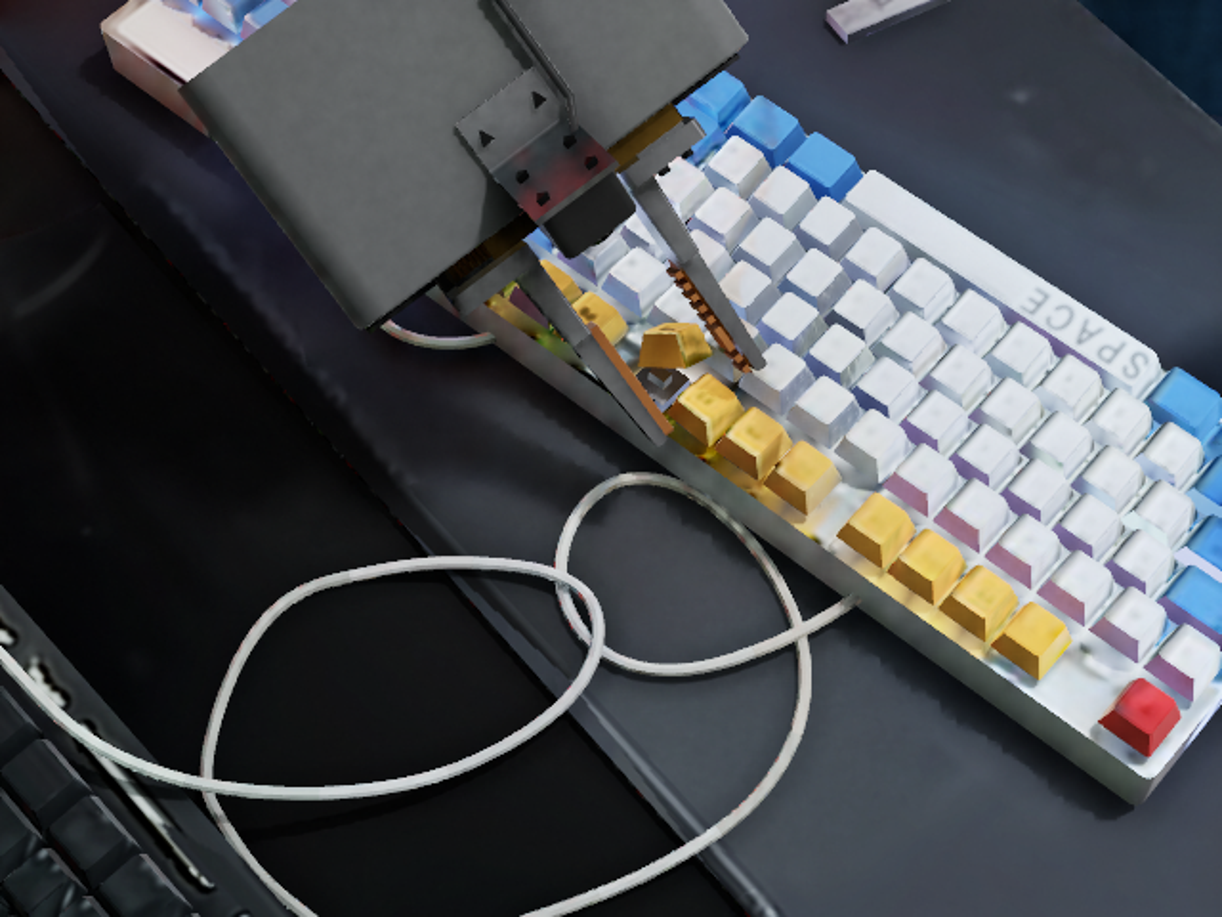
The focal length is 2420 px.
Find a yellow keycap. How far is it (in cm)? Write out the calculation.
Location: (692, 405)
Endpoints: (686, 429), (728, 388)
Size in the image = √((728 − 686)² + (429 − 388)²) = 59 px
Physical size ≈ 1.7 cm
Distance = focal length × physical size ÷ size in the image = 2420 × 1.7 ÷ 59 = 69.7 cm
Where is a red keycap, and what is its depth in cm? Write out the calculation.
Location: (1146, 725)
Endpoints: (1123, 740), (1160, 691)
Size in the image = √((1160 − 1123)² + (740 − 691)²) = 61 px
Physical size ≈ 1.7 cm
Distance = focal length × physical size ÷ size in the image = 2420 × 1.7 ÷ 61 = 67.4 cm
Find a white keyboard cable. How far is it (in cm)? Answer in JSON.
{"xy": [573, 522], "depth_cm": 73.3}
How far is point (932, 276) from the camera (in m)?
0.744
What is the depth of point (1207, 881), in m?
0.678
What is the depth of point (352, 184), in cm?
66.4
